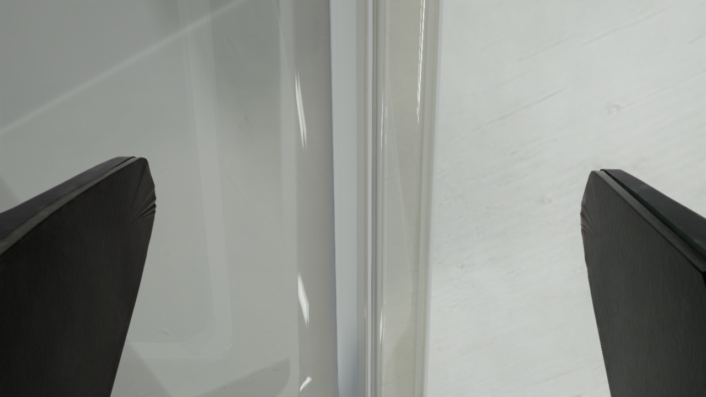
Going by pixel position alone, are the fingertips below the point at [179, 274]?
no
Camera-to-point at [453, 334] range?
~27.6 centimetres
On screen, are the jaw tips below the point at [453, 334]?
no
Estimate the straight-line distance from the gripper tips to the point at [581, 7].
~11.5 centimetres
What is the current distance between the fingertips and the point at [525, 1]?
~10.8 centimetres
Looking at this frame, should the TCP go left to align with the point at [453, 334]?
no
